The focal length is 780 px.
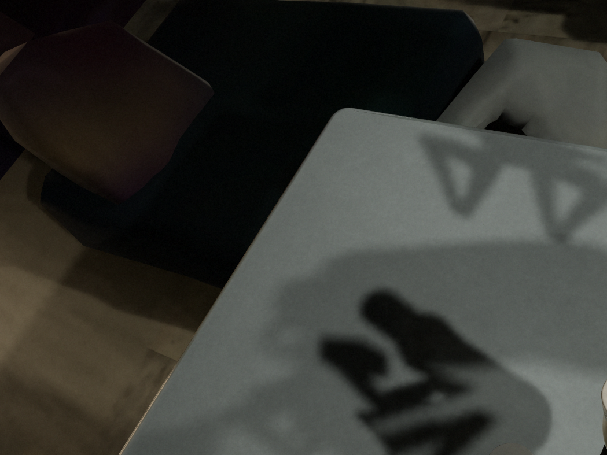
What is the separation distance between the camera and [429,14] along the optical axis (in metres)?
1.863

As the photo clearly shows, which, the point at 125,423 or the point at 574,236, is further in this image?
the point at 125,423

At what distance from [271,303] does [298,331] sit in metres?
0.058

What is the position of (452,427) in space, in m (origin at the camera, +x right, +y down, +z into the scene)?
(0.147, 0.198, 0.772)

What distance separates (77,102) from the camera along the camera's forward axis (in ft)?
5.463

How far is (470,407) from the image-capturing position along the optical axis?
77.7 cm

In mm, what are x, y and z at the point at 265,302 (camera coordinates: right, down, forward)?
(-46, 91, 945)

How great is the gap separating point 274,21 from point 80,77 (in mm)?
605

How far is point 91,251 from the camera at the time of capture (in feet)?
7.168

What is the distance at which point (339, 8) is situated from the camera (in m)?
1.999

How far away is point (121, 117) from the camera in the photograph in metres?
1.759

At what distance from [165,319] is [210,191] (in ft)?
1.266

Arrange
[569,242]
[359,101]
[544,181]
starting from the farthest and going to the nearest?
[359,101]
[544,181]
[569,242]

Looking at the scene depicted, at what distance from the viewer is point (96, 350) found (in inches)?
77.53

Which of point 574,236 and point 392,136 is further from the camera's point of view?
point 392,136

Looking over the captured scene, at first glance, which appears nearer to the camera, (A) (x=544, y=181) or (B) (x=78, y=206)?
(A) (x=544, y=181)

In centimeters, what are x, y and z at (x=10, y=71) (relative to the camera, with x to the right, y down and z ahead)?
(-60.9, -32.5, 160.1)

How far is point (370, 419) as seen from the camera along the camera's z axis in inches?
31.79

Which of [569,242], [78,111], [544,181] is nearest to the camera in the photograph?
[569,242]

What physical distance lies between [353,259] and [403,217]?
0.080 m

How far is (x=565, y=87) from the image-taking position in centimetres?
176.6

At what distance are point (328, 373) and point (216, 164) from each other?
104.0cm

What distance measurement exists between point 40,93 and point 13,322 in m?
0.790
